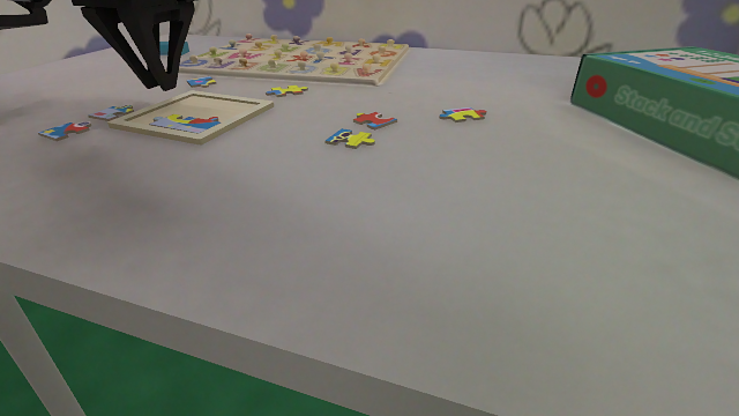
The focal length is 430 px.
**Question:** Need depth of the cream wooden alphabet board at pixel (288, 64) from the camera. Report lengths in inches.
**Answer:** 21.9 inches

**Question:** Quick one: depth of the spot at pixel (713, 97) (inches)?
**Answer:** 11.7 inches

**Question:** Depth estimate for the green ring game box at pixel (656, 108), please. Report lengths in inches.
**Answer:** 13.3 inches

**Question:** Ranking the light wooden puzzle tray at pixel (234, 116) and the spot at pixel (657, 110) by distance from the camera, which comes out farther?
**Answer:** The light wooden puzzle tray at pixel (234, 116)

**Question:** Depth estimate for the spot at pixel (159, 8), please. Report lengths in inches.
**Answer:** 13.8 inches

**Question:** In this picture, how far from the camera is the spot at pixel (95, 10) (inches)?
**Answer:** 13.6 inches

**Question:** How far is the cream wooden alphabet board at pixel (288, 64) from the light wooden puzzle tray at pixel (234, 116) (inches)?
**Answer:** 7.7 inches

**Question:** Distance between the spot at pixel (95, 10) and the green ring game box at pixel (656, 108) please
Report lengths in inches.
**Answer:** 18.0 inches

